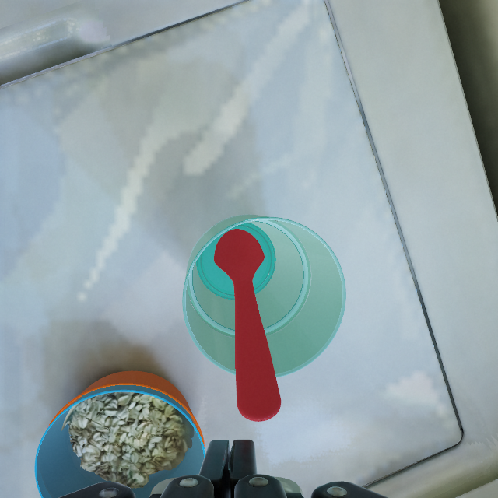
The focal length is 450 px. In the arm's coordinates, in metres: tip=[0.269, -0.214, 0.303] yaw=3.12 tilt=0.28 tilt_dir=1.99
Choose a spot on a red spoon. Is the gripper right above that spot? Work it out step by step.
Red spoon: pixel (251, 338)
Where the gripper would land: (209, 303)
Offset right in the image: about 0.018 m
Offset up in the image: about 0.014 m (measured parallel to the ground, though from here the point appears below the landing spot)
Image right, in the arm's axes = (cos(yaw), sin(yaw)) = (cos(3.12), sin(3.12)) = (-1.000, 0.022)
Image up, in the arm's axes = (-sin(yaw), cos(yaw)) = (-0.022, -1.000)
Move = offset right * image right + offset up * image up = 0.018 * (-1.000, 0.022) + 0.014 * (-0.022, -1.000) = (-0.018, -0.014) m
New position = tip + move = (0.269, -0.214) + (-0.018, -0.014) = (0.251, -0.228) m
Distance to move = sqrt((-0.018)^2 + (-0.014)^2) = 0.023 m
Lined up (within 0.02 m)? 0.023 >= 0.02, so no
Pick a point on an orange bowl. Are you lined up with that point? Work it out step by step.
Orange bowl: pixel (172, 390)
Where the gripper would land: (209, 303)
Offset right in the image: about -0.031 m
Offset up in the image: about -0.061 m
Image right, in the arm's axes = (cos(yaw), sin(yaw)) = (cos(3.12), sin(3.12)) = (-1.000, 0.022)
Image up, in the arm's axes = (-sin(yaw), cos(yaw)) = (-0.022, -1.000)
Move = offset right * image right + offset up * image up = -0.031 * (-1.000, 0.022) + (-0.061) * (-0.022, -1.000) = (0.032, 0.060) m
New position = tip + move = (0.269, -0.214) + (0.032, 0.060) = (0.301, -0.154) m
Distance to move = sqrt(0.032^2 + 0.060^2) = 0.068 m
Lined up (within 0.02 m)? 0.068 >= 0.02, so no
